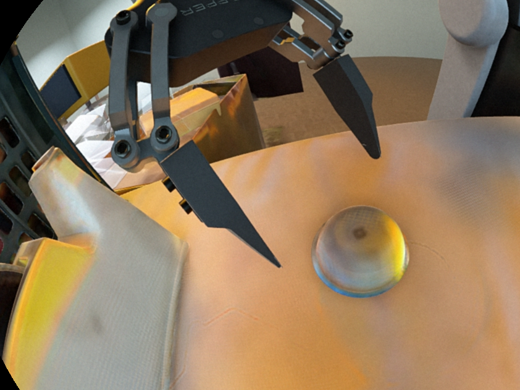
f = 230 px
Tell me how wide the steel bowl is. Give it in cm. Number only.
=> 5.0
